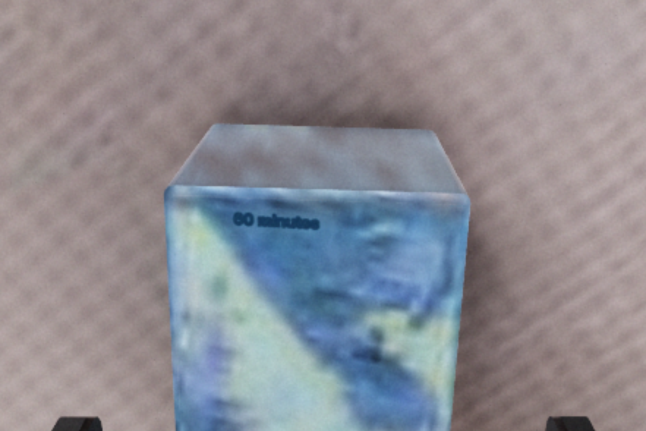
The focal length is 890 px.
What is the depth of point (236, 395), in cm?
21.7
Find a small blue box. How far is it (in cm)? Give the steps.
Position in the image: (342, 333)
Opposite edges: (169, 307), (459, 314)
Span in the image = √((459 − 169)² + (314 − 307)²) = 290 px
Real span ≈ 6.8 cm
Distance from the camera = focal length × real span ÷ span in the image = 890 × 6.8 ÷ 290 = 20.9 cm
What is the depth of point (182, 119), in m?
0.274
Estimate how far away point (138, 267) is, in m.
0.293
